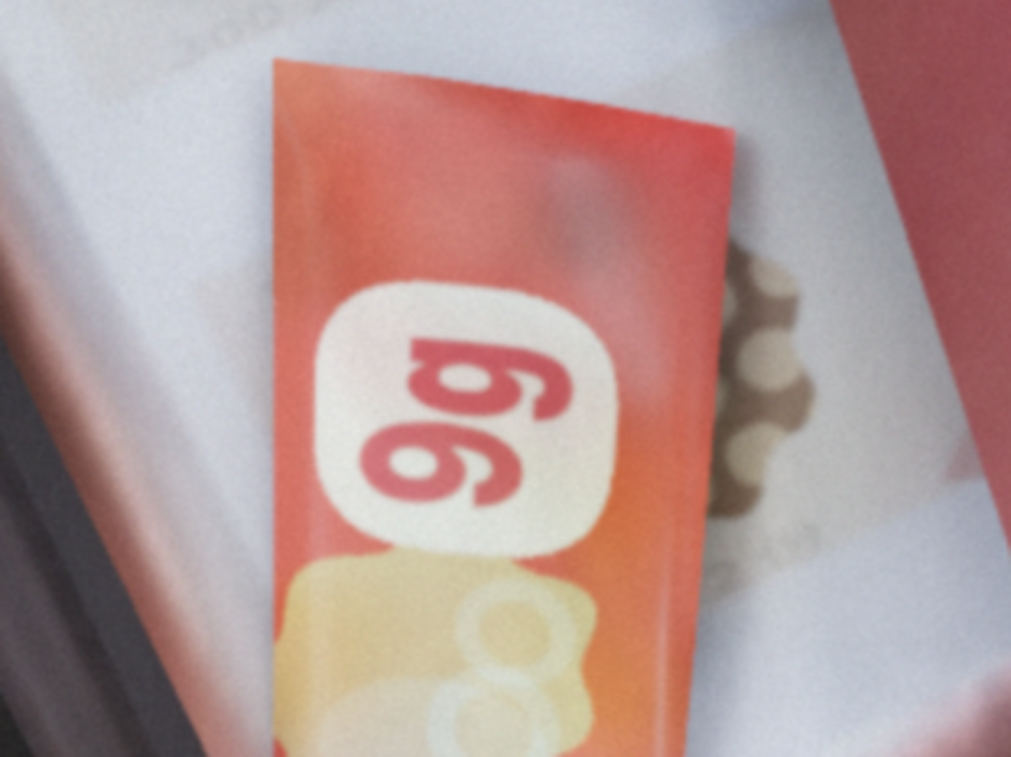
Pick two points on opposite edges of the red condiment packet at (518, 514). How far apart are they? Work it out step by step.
Physical span ≈ 4.1 cm
Opposite edges: (273, 496), (704, 529)
Span in the image = sqrt((704 - 273)^2 + (529 - 496)^2) = 432 px
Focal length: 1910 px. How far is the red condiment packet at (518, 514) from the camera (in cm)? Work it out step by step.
Distance = focal length * physical span / span in the image = 1910 * 4.1 / 432 = 18.1 cm
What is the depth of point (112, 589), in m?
0.185
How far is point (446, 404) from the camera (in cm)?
17.8
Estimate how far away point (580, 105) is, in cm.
18.9
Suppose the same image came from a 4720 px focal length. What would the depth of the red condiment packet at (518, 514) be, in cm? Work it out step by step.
Distance = focal length * physical span / span in the image = 4720 * 4.1 / 432 = 44.8 cm
